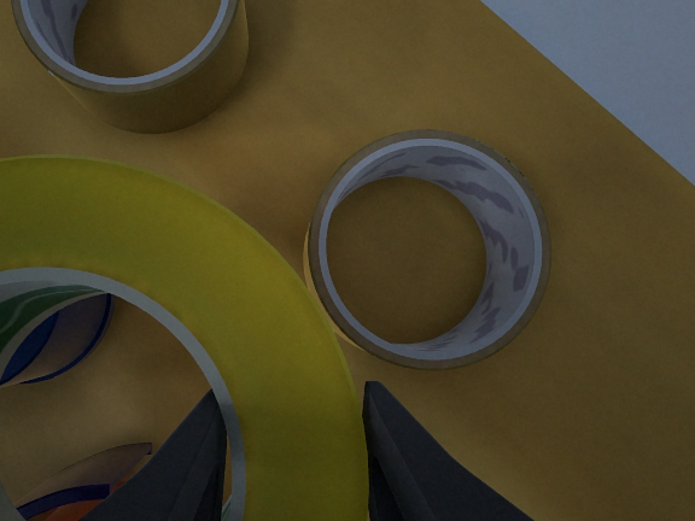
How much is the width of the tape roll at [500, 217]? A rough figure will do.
9cm
